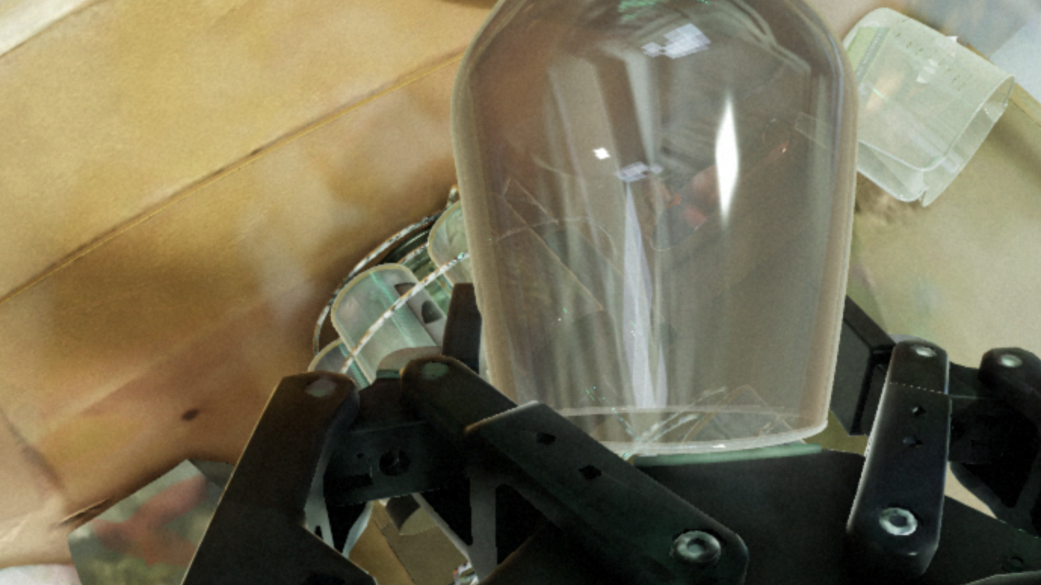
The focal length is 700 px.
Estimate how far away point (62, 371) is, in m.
0.24
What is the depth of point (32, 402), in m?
0.23
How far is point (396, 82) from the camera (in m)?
0.26
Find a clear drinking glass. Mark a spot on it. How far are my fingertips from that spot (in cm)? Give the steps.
Where the fingertips would meet: at (642, 305), depth ≈ 17.0 cm
Clear drinking glass: at (644, 235), depth ≈ 11.1 cm
Forward = object depth - fingertip depth = 11.1 - 17.0 = -5.9 cm
Right of the fingertips ≈ -1.0 cm
Down from the fingertips ≈ -2.0 cm
Distance = √(forward² + right² + down²) = √((-5.9)² + (-1.0)² + (-2.0)²) = 6.3 cm
